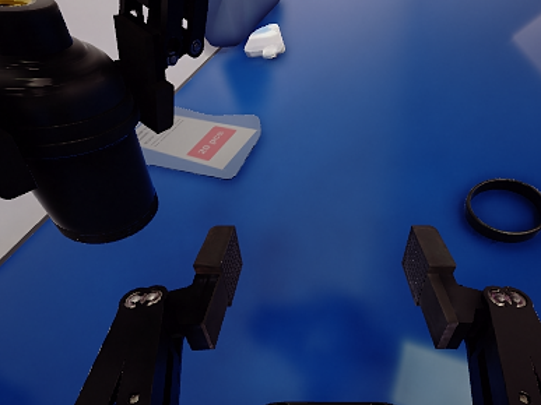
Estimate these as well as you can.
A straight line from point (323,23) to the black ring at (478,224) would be 0.364 m long.
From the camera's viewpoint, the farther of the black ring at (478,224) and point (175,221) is point (175,221).
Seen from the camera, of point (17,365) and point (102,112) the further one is point (17,365).
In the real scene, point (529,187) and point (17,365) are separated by 0.332 m, point to point.
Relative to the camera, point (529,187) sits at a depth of 0.139 m.
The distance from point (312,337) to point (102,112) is 0.131 m.
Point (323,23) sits 0.393 m from the camera.
